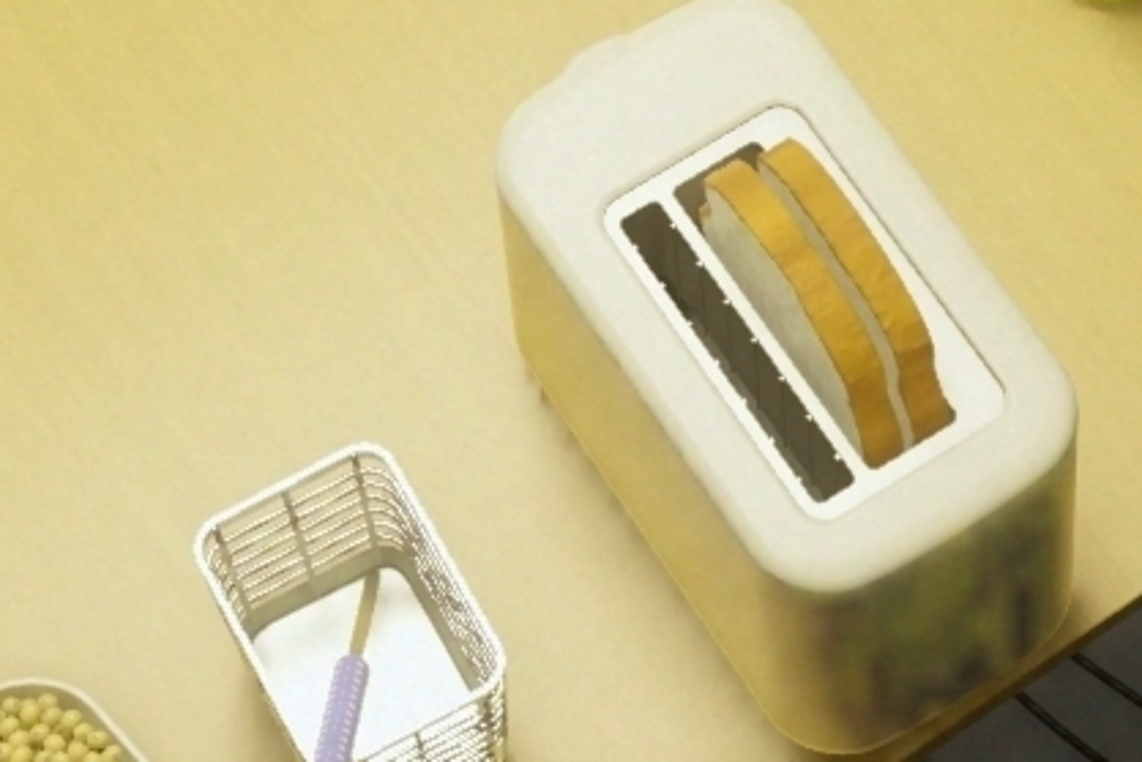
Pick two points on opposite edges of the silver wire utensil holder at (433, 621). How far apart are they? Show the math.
Real span ≈ 8.2 cm
Edges: (259, 690), (464, 583)
Apparent span = √((464 − 259)² + (690 − 583)²) = 231 px
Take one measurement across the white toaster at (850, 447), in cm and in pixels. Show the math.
Real span ≈ 27.3 cm
Edges: (580, 52), (1004, 671)
Apparent span = √((1004 − 580)² + (671 − 52)²) = 750 px
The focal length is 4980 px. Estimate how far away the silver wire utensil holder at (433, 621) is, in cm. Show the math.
Distance = focal length × real span ÷ apparent span = 4980 × 8.2 ÷ 231 = 176.8 cm
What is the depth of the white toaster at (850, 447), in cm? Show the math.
Distance = focal length × real span ÷ apparent span = 4980 × 27.3 ÷ 750 = 181.3 cm
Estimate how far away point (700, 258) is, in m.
1.74
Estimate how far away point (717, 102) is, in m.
1.77
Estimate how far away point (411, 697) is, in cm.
184.5
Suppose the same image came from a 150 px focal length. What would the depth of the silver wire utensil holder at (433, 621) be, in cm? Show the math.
Distance = focal length × real span ÷ apparent span = 150 × 8.2 ÷ 231 = 5.3 cm
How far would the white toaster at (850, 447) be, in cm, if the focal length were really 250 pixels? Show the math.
Distance = focal length × real span ÷ apparent span = 250 × 27.3 ÷ 750 = 9.1 cm
